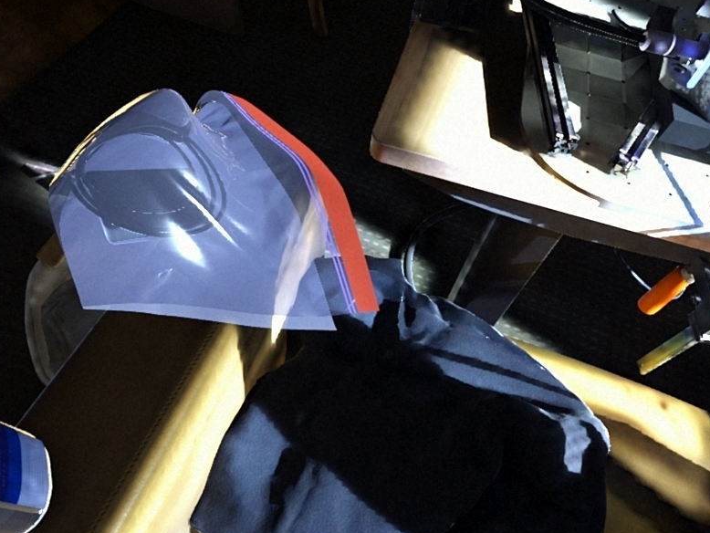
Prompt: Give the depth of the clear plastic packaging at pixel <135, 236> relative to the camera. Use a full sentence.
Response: The camera is separated from the clear plastic packaging at pixel <135, 236> by 33.2 cm.

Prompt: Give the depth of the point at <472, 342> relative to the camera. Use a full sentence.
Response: The camera is separated from the point at <472, 342> by 52.3 cm.

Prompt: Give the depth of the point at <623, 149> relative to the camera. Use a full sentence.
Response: The camera is separated from the point at <623, 149> by 42.8 cm.

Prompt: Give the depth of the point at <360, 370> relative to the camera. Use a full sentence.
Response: The camera is separated from the point at <360, 370> by 51.6 cm.

